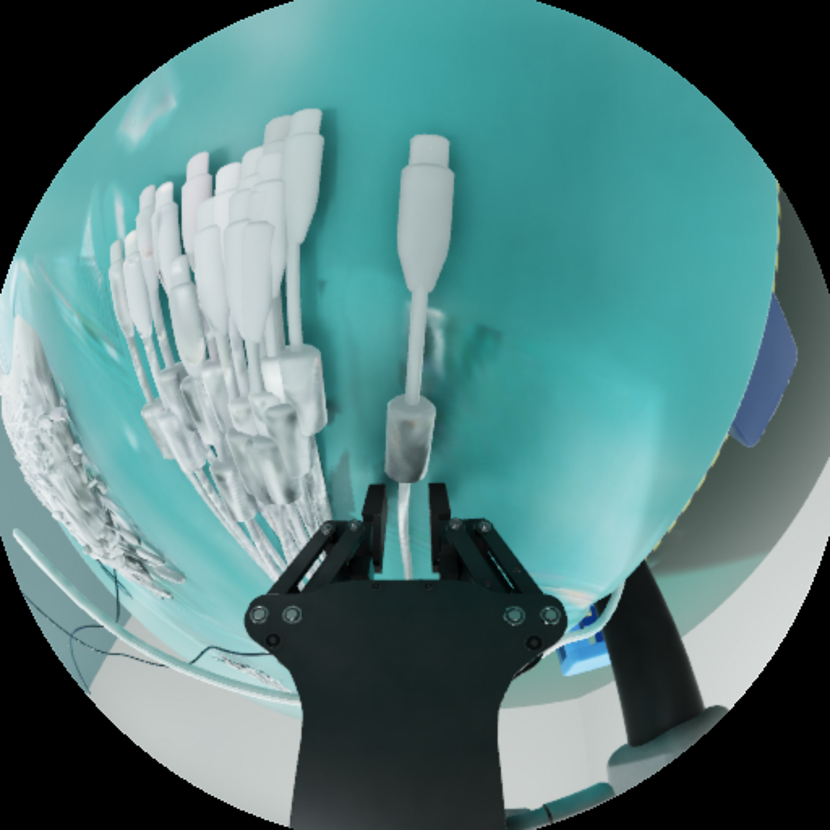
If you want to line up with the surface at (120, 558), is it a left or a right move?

left

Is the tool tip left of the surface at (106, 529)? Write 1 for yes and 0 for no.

0

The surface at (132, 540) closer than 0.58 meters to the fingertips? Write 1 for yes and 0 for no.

1

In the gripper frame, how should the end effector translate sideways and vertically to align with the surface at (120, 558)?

left 0.392 meters, down 0.181 meters

